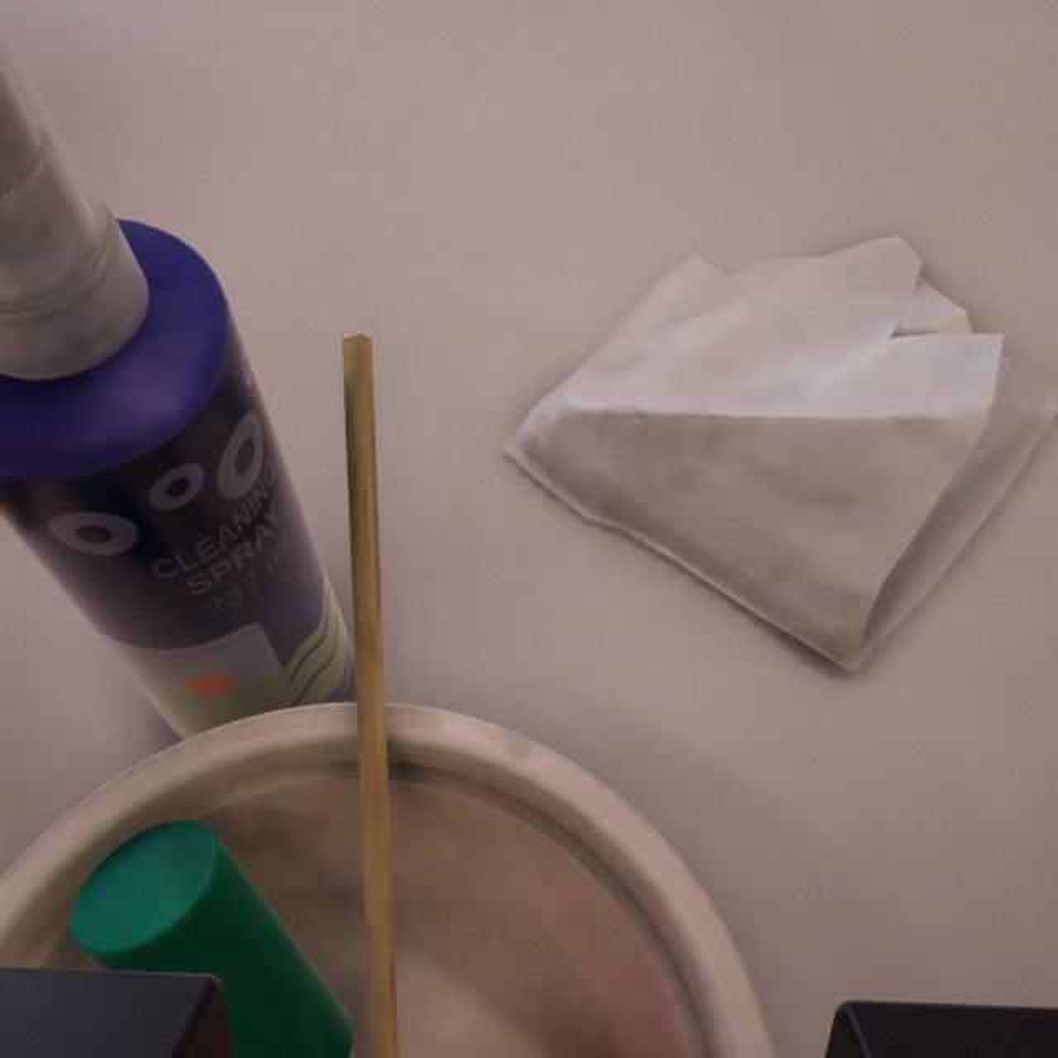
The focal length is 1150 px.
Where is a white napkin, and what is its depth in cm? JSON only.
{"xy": [695, 407], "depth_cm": 31.0}
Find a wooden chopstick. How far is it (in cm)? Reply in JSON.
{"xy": [384, 982], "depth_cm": 21.3}
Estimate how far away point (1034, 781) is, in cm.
28.3
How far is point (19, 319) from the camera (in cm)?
16.0
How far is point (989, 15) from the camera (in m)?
0.433
